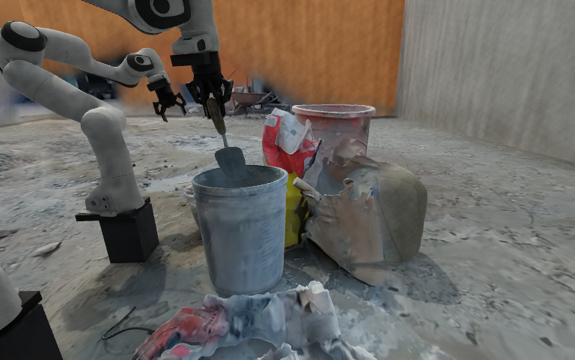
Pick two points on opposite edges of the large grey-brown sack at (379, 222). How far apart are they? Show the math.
Real span ≈ 40.9 cm
Edges: (304, 197), (421, 236)
Span in pixels = √((421 − 304)² + (236 − 197)²) = 123 px
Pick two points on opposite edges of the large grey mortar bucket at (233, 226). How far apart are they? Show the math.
Real span ≈ 27.2 cm
Edges: (200, 230), (285, 230)
Span in pixels = 285 − 200 = 85 px
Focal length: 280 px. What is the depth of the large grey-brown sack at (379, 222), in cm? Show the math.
Distance from the camera = focal length × real span / span in pixels = 280 × 40.9 / 123 = 93.1 cm
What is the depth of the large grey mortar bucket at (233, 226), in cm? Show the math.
Distance from the camera = focal length × real span / span in pixels = 280 × 27.2 / 85 = 89.6 cm
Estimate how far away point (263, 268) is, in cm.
90.0
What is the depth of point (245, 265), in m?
0.871
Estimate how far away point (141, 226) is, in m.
1.115
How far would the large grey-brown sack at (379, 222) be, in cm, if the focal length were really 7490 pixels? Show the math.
Distance from the camera = focal length × real span / span in pixels = 7490 × 40.9 / 123 = 2490.6 cm
